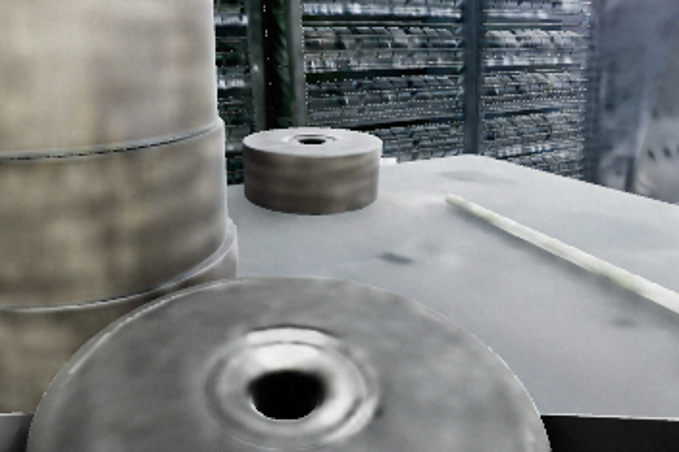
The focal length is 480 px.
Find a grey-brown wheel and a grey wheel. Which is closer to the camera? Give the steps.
Grey-brown wheel: at (2, 237), depth ≈ 11.8 cm
Grey wheel: at (274, 170), depth ≈ 30.8 cm
Compare the depths: 11.8 < 30.8
Closer: grey-brown wheel
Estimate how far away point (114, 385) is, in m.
0.098
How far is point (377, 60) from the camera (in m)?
1.339
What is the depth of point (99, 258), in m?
0.125
